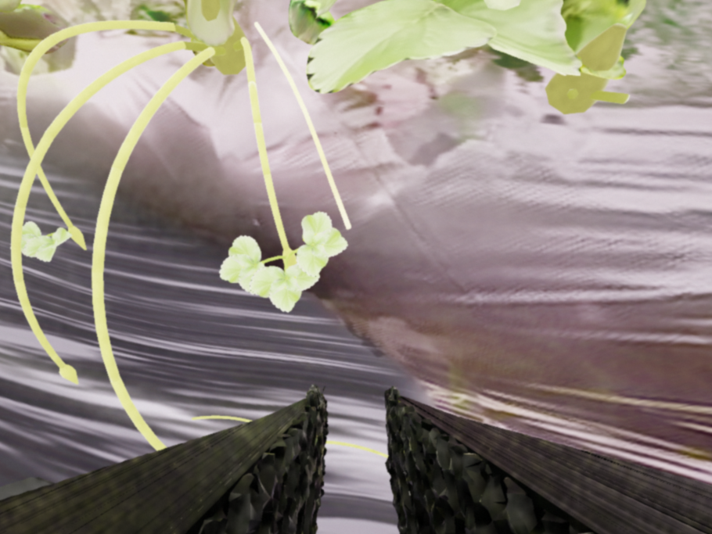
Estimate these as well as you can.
**Question:** Distance, the yellow green runner at (x=20, y=286) to the green plant at (x=29, y=68)? (Unit: millimetres)
**Answer:** About 119 millimeters.

**Question:** From where this photo was taken, how far away is the spot at (x=329, y=240)? (Unit: millimetres)
**Answer:** About 132 millimeters.

**Question:** Please compare the spot at (x=163, y=23) and the spot at (x=559, y=50) and say which is nearer to the camera.
**Answer:** The spot at (x=559, y=50).

**Question:** Please determine how far apart the spot at (x=350, y=55) and the spot at (x=313, y=251) are. (Unit: millimetres)
**Answer:** About 85 millimeters.

